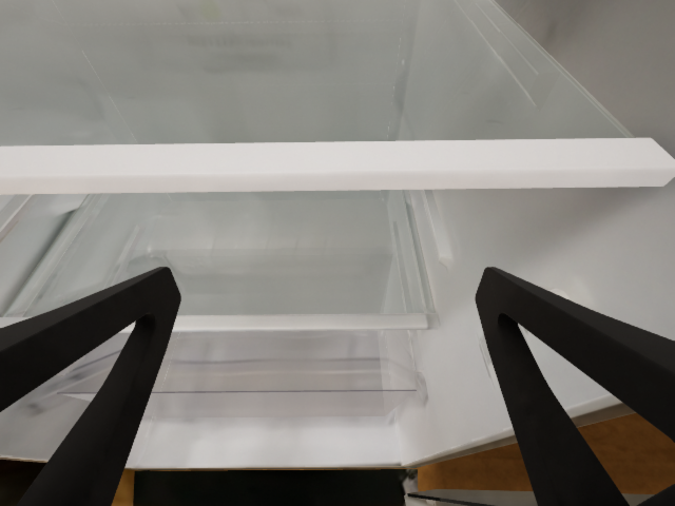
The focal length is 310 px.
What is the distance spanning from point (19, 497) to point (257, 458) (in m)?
0.352

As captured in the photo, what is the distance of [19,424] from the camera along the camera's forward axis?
0.341 metres

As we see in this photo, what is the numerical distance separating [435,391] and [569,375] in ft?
0.707

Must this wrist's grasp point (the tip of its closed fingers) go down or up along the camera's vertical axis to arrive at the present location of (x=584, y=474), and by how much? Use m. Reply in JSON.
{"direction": "down", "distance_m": 0.041}

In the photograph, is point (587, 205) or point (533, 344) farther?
point (533, 344)

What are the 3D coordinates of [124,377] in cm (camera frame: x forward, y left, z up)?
(8.2, 5.6, -3.3)

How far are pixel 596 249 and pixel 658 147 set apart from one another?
0.043 meters

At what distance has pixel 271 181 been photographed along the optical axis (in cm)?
8.9

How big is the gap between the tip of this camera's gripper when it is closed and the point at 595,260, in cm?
10.8

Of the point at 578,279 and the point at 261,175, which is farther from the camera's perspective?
the point at 578,279

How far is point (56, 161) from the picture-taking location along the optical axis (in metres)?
0.091

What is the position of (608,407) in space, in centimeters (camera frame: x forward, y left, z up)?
(13.9, -12.2, -7.0)

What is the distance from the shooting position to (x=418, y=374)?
1.318ft

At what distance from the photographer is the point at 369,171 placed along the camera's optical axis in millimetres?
87

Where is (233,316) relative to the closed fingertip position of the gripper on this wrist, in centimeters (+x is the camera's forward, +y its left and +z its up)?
(21.0, 10.2, -5.5)

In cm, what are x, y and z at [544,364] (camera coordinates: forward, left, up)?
(15.4, -10.4, -5.6)

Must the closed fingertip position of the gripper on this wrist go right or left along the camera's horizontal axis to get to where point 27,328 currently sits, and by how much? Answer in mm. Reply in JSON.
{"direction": "left", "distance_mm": 55}

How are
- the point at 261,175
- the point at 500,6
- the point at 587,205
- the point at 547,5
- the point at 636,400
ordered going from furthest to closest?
the point at 500,6
the point at 547,5
the point at 587,205
the point at 261,175
the point at 636,400

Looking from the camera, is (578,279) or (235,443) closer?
(578,279)

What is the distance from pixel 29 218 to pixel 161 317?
39.9 cm

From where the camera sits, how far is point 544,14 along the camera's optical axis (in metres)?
0.148

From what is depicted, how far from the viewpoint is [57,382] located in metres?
0.386

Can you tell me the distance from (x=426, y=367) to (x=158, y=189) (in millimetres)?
349

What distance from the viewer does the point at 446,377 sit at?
0.969 ft

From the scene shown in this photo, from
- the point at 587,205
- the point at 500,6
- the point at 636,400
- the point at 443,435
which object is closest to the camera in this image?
the point at 636,400

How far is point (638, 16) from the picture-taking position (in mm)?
103

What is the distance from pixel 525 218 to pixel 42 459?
57.0 centimetres
